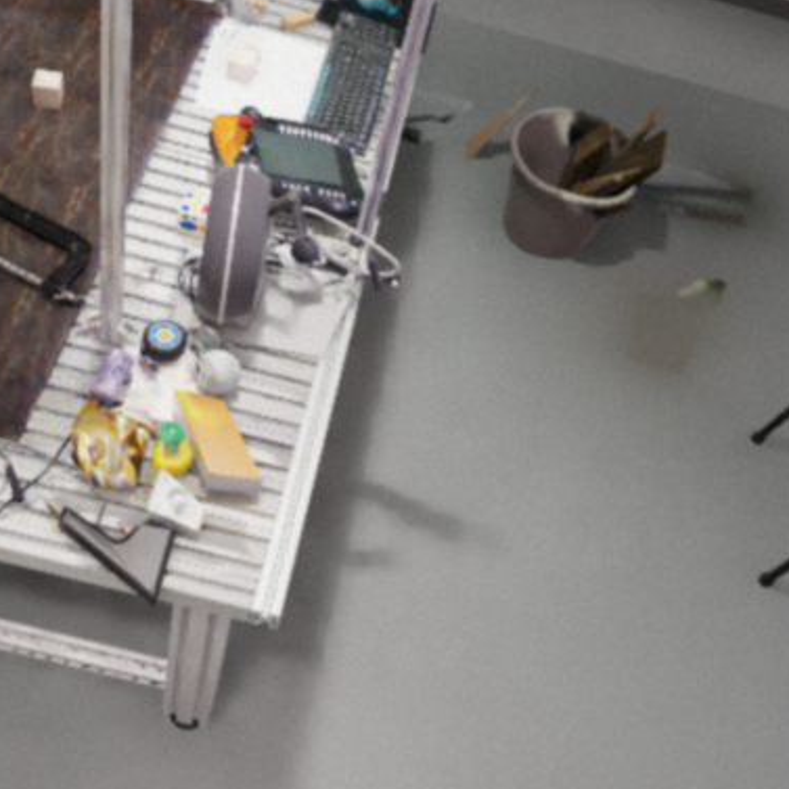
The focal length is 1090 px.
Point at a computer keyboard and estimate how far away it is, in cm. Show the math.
Pixel: (354, 44)
Edge pixels: (320, 71), (382, 93)
Apparent size = sqrt((382 - 320)**2 + (93 - 71)**2) = 66 px
Physical size ~ 14.0 cm
Depth = focal length * physical size / apparent size = 1090 * 14.0 / 66 = 231.2 cm
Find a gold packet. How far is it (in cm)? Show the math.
Pixel: (109, 457)
Edge pixels: (71, 431), (142, 458)
Apparent size = sqrt((142 - 71)**2 + (458 - 431)**2) = 76 px
Physical size ~ 11.6 cm
Depth = focal length * physical size / apparent size = 1090 * 11.6 / 76 = 166.4 cm
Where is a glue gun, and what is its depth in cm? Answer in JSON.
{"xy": [143, 559], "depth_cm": 156.9}
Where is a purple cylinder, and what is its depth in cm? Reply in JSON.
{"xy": [111, 377], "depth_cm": 173.4}
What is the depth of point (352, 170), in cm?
210.8
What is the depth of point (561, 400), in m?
2.913
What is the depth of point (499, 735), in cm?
232.6
